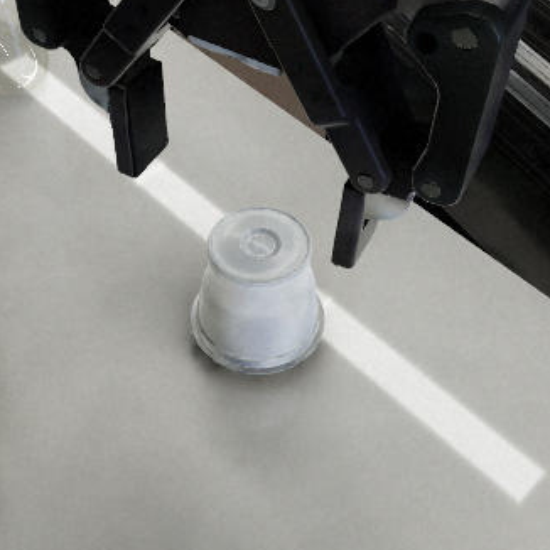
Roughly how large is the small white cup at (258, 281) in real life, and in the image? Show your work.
Actual size ≈ 6.2 cm
Endpoints: (258, 206), (258, 374)
Apparent size = 374 − 206 = 168 px
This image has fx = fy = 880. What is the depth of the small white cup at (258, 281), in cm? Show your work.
Distance from the camera = focal length × actual size / apparent size = 880 × 6.2 / 168 = 32.5 cm
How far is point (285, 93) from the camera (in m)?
1.784
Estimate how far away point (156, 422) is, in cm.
31.6
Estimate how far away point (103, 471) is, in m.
0.302
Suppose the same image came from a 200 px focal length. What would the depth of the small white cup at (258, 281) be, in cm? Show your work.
Distance from the camera = focal length × actual size / apparent size = 200 × 6.2 / 168 = 7.4 cm
